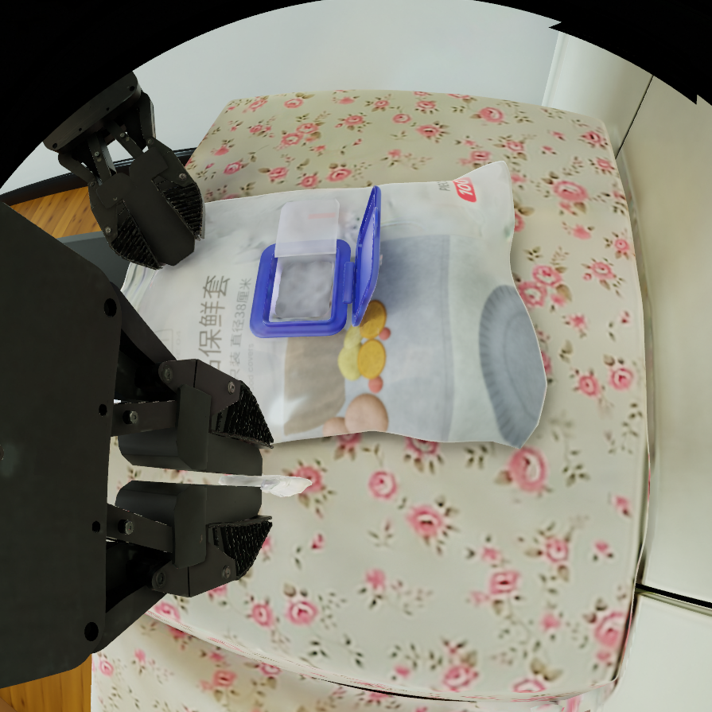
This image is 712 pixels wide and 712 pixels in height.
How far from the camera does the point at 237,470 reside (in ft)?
0.532

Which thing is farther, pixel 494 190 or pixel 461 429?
pixel 494 190

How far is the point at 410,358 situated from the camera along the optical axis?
20.9 centimetres

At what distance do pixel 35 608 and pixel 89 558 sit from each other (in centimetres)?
1.7

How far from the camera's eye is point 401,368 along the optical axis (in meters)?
0.210

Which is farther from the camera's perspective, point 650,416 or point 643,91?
point 643,91

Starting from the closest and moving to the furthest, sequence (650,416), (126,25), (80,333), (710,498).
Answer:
(126,25), (80,333), (710,498), (650,416)

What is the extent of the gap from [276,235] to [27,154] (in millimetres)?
289

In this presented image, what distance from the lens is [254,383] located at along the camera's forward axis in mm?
255

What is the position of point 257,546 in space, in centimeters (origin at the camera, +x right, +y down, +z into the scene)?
(-4.5, 8.2, 16.2)

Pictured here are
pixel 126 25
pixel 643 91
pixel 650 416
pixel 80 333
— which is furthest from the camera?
pixel 643 91

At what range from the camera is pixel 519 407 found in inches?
7.93

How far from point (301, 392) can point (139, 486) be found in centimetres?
12.6

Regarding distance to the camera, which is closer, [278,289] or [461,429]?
[461,429]

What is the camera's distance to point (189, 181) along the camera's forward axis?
261mm

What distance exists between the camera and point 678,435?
0.192 metres

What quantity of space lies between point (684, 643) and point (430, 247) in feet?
0.878

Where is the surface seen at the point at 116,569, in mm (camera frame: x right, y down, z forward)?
(-73, 60, 95)

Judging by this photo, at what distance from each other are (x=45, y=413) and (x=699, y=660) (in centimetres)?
26.0

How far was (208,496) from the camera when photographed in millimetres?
133

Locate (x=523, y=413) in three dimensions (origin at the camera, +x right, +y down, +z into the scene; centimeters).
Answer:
(9.0, 3.0, 20.3)

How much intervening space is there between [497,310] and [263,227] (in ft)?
0.586

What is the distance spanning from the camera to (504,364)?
0.689ft
